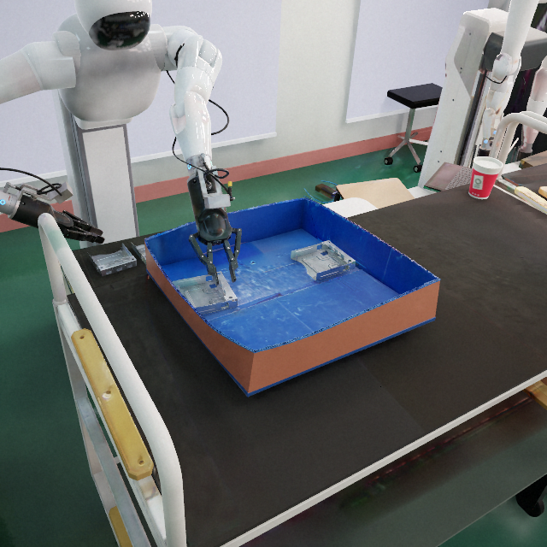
**Could you estimate how far the silver metal accessory at pixel (x=330, y=267) is from the camera, in metres?**
1.33 m

**Tell me the distance from the camera to the red cup at pixel (x=484, y=173). Answer in metres.**
1.65 m

**What is the distance between the spot at pixel (x=345, y=325) and the silver metal accessory at pixel (x=330, y=267), measured point to point, in metres?**
0.35 m

**Is the spot at pixel (x=69, y=85) nearer the camera than the spot at pixel (x=197, y=431), or is it the reverse?**
the spot at pixel (x=197, y=431)

**Let me know the depth of the spot at pixel (x=498, y=388). Answer in metres.**
1.07 m

**How long would a straight line from the red cup at pixel (x=484, y=173) to the spot at pixel (x=498, y=388) be, in metres?**
0.80 m

